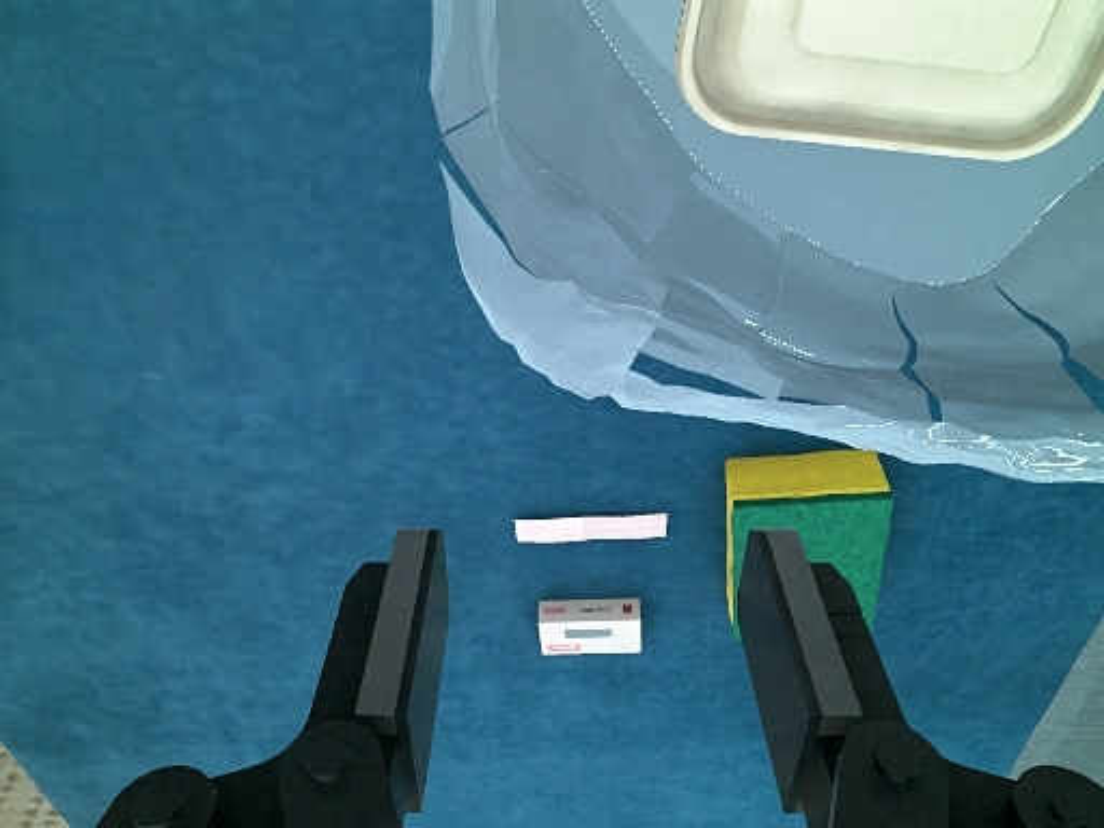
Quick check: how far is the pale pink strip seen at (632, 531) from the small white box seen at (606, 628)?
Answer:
Roughly 2.6 in
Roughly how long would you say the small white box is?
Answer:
Roughly 2.2 in
